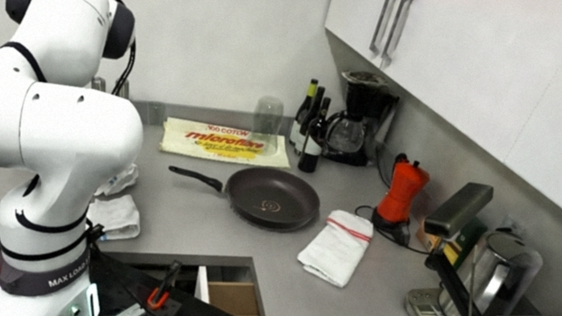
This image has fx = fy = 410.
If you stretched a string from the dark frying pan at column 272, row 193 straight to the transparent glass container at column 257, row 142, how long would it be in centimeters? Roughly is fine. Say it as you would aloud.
twenty-nine centimetres
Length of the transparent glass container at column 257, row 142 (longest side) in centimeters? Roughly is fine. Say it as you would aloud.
twenty-four centimetres
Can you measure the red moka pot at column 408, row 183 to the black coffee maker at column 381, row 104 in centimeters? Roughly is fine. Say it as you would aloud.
forty-nine centimetres
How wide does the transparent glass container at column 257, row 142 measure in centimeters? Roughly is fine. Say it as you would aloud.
eleven centimetres
